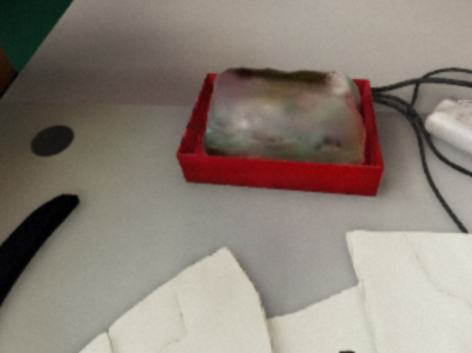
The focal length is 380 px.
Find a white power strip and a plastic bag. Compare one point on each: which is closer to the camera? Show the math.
White power strip: pixel (437, 122), depth ≈ 44.6 cm
Plastic bag: pixel (238, 123), depth ≈ 39.8 cm
Compare the depths: 39.8 < 44.6
Answer: plastic bag
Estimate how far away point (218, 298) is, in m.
0.34
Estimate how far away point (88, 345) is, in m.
0.31
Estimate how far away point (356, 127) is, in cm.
39.9
